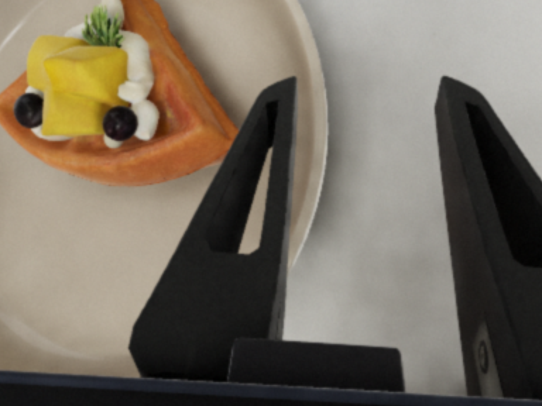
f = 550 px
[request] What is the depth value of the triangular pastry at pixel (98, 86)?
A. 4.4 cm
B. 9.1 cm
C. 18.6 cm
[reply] C. 18.6 cm
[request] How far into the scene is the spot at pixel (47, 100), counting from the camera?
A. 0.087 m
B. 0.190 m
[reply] B. 0.190 m
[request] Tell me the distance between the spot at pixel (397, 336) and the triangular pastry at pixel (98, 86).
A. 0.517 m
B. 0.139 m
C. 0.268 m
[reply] B. 0.139 m
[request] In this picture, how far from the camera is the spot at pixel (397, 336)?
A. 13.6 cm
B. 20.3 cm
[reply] B. 20.3 cm
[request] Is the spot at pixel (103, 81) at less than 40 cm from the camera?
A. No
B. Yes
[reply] B. Yes
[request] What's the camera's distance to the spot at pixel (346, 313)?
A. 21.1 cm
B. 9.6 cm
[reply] A. 21.1 cm
